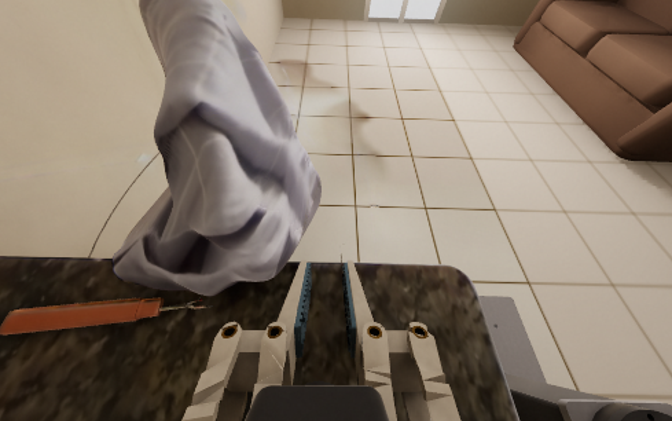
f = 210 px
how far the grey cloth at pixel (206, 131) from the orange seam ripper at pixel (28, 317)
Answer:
I'd say 18.4 cm.
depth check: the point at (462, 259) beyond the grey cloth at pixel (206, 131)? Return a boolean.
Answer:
true
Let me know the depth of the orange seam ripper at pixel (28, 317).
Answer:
13.8 cm or so.
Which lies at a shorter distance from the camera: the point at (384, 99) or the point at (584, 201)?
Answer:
The point at (584, 201) is the nearer one.
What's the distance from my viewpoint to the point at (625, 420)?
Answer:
The point at (625, 420) sits about 24.0 cm away.
